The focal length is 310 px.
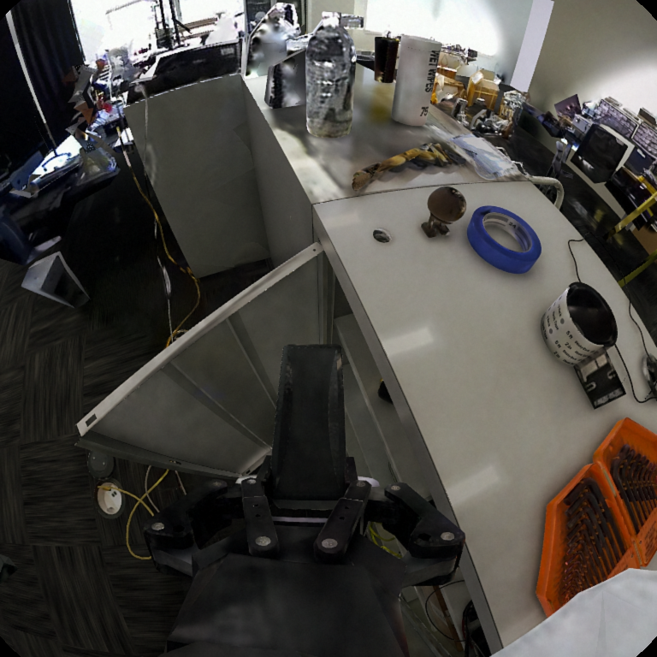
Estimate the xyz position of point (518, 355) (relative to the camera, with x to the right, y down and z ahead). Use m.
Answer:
(0.212, 0.030, 0.300)

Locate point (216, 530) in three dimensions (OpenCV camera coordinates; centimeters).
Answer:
(-6.0, 10.8, 13.4)

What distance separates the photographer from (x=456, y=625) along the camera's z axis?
371mm

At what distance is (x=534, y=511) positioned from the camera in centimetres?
21.7

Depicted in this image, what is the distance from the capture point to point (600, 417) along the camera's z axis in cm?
25.9

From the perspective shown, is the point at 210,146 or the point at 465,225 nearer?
the point at 465,225

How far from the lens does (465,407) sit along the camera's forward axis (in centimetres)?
27.3

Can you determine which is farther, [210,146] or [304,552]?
[210,146]

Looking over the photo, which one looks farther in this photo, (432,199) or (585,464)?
(432,199)

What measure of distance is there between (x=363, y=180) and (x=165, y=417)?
484 millimetres

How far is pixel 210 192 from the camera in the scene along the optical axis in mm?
1253

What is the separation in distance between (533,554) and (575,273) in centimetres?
39.5

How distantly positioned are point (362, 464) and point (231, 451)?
533 millimetres

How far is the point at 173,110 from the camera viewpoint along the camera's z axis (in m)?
0.863

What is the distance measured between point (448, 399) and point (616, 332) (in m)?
0.230

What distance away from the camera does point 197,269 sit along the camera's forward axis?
1616 mm

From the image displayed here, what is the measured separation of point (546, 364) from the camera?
29.5 centimetres

